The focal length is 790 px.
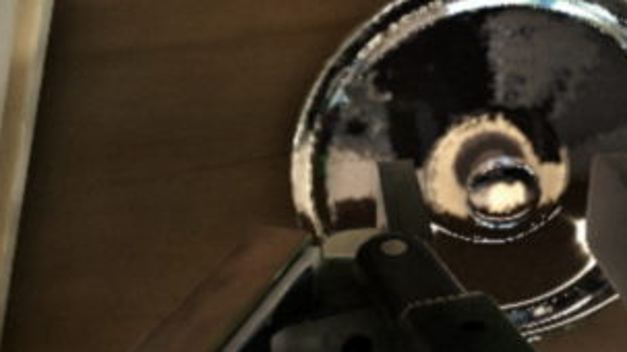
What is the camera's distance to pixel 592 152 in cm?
18.7

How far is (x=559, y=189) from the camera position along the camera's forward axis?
19.0 centimetres

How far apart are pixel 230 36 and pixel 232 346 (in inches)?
3.86

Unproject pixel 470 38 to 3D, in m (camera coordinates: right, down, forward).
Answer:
(0.035, -0.030, 0.178)

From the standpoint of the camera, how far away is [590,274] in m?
0.202

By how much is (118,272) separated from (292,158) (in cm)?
5.7

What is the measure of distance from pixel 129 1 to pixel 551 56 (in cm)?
9.5

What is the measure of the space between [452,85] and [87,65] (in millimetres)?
84

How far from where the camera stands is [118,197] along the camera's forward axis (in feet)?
0.645

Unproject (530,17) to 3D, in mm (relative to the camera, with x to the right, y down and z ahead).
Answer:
(48, -35, 177)

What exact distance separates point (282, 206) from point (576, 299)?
0.080 metres

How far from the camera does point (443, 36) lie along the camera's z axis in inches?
7.02

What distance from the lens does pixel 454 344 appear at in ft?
0.299

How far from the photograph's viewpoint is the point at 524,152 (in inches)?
7.35

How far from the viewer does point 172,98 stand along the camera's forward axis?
0.611 feet

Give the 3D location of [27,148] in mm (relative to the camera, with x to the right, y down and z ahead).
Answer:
(-68, -7, 187)

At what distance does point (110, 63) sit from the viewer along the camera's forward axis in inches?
7.21
